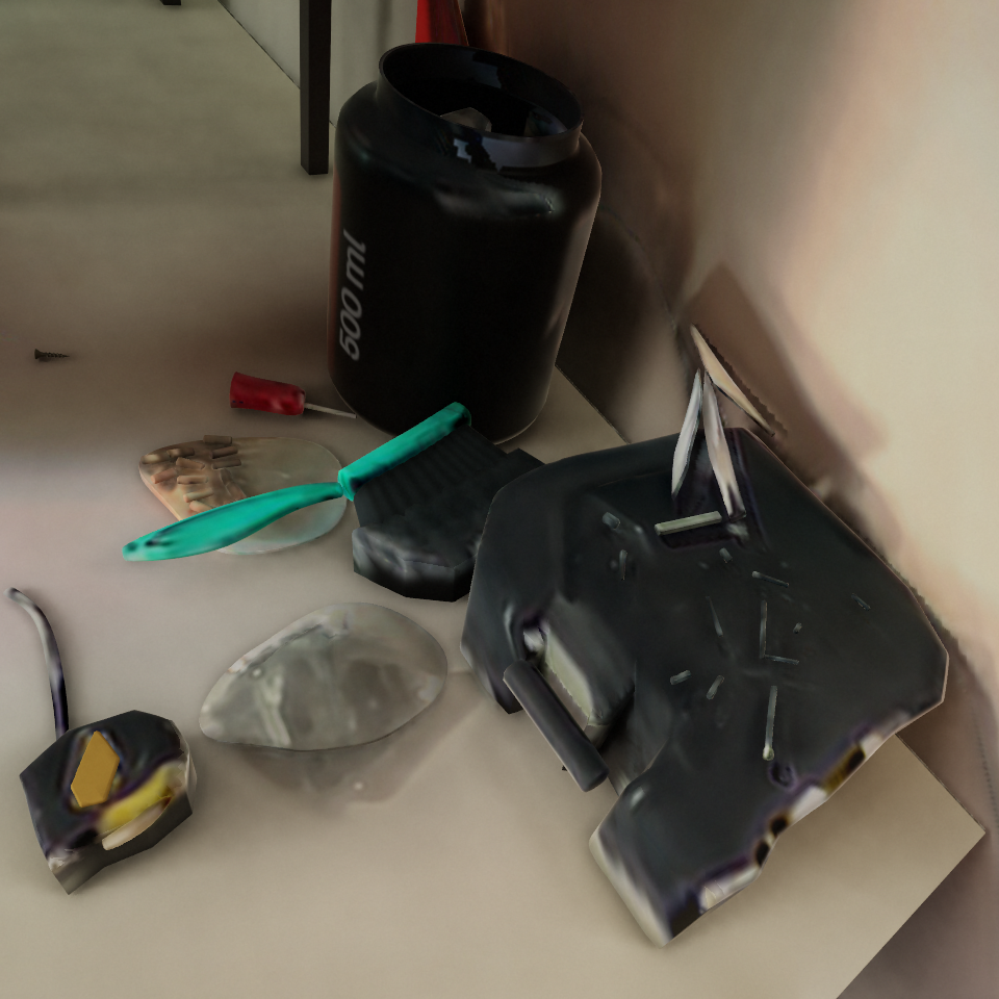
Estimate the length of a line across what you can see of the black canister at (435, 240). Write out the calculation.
Physical size ≈ 15.0 cm
Opposite edges: (331, 233), (584, 251)
Size in pixels = sqrt((584 - 331)^2 + (251 - 233)^2) = 254 px
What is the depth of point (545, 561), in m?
0.406
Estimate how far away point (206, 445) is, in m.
0.505
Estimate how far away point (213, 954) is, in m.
0.337
